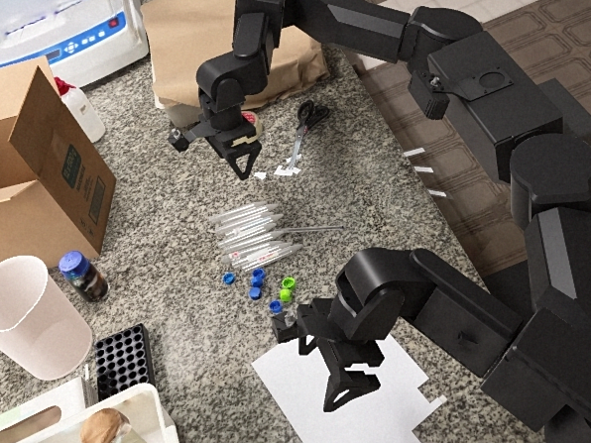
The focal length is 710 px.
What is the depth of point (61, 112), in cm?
143.0
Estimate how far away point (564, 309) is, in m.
0.871
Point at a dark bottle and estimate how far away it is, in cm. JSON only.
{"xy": [94, 284], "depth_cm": 134.6}
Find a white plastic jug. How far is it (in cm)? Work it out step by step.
Position in the image: (41, 321)
Edge pixels: (5, 354), (56, 283)
Size in pixels = √((56 - 5)² + (354 - 283)²) = 87 px
True size ≈ 14.0 cm
Distance = focal length × true size / size in pixels = 710 × 14.0 / 87 = 114.3 cm
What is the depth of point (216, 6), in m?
1.853
